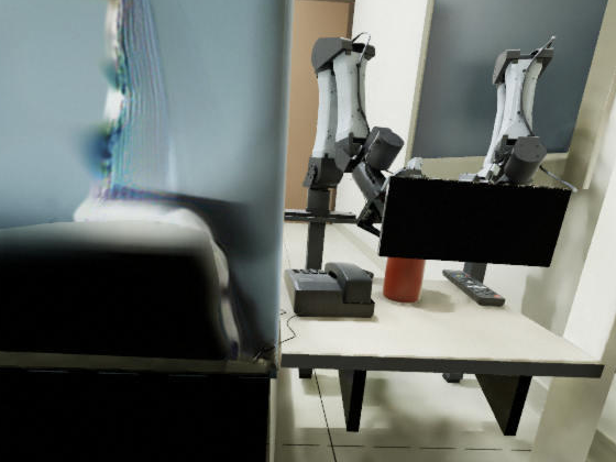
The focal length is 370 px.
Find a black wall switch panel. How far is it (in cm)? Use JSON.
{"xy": [530, 213], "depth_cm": 46.1}
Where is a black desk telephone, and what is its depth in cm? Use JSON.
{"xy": [312, 286], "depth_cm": 62.6}
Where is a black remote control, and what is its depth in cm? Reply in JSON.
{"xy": [480, 293], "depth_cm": 73.9}
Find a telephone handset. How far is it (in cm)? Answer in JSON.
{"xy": [349, 277], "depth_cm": 62.3}
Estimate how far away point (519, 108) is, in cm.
81.2
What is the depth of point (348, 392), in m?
0.553
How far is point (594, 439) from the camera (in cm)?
84.5
